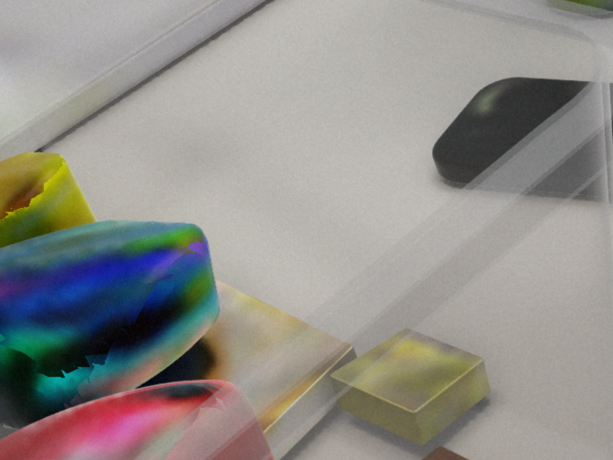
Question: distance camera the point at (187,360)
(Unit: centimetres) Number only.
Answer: 57.8

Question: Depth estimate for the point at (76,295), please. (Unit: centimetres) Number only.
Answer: 55.2

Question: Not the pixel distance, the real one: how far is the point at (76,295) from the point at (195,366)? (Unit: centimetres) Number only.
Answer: 4.1

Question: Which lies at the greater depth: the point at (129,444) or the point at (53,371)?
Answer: point at (53,371)

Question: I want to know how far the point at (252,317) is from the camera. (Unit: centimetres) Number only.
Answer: 58.5

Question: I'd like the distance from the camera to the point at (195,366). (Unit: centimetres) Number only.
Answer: 57.5

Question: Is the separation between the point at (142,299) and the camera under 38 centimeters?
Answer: No.

